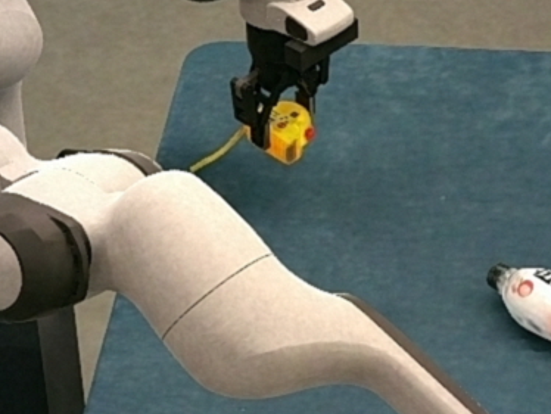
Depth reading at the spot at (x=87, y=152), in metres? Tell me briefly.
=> It's about 2.03 meters away.
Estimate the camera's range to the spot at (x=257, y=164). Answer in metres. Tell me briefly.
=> I'd say 2.91 meters.
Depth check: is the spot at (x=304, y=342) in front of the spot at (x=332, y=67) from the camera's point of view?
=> Yes
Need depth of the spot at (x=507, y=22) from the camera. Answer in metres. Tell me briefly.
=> Looks like 4.51 meters.
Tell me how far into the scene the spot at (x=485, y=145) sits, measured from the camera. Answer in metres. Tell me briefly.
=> It's roughly 2.92 meters from the lens.
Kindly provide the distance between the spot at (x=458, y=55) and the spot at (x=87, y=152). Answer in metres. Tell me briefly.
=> Approximately 1.13 meters.
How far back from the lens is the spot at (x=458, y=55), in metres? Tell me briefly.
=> Close to 3.08 meters.
